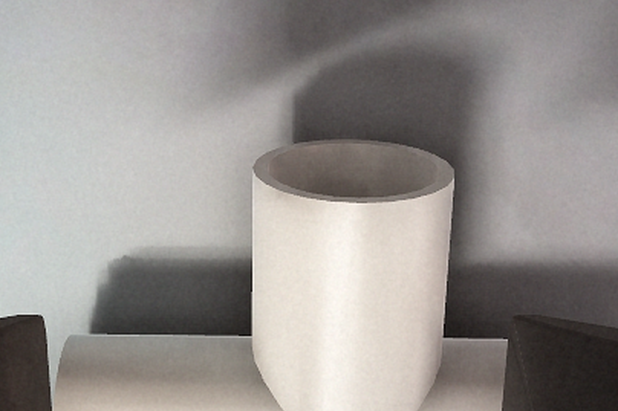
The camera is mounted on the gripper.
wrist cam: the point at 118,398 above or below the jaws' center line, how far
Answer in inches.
0.6 inches down
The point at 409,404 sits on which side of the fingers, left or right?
right
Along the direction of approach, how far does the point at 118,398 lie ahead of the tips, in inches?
roughly 1.0 inches
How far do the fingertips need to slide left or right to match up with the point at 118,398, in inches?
0.7 inches left
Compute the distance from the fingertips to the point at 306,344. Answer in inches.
roughly 0.9 inches
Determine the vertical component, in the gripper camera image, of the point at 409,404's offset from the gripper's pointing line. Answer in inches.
0.6 inches down
